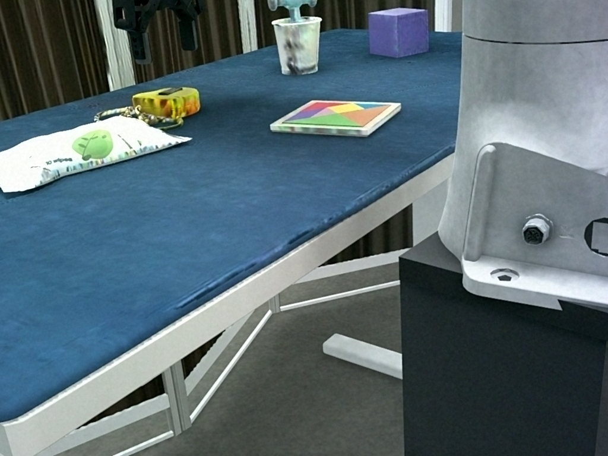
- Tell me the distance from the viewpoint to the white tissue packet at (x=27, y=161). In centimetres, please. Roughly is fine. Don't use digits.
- seventy-three centimetres
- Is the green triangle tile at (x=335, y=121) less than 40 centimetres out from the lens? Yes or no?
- no
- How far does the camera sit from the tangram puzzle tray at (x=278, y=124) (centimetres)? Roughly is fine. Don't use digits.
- eighty-three centimetres
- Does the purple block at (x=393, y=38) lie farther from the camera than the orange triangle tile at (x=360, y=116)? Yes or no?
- yes
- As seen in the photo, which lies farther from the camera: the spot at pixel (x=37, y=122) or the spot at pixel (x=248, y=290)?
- the spot at pixel (x=37, y=122)
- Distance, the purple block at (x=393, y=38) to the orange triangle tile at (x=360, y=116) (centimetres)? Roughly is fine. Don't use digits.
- forty-one centimetres
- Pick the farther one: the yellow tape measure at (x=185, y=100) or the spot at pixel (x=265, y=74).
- the spot at pixel (x=265, y=74)
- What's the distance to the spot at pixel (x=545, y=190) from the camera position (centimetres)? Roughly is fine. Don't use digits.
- forty-one centimetres
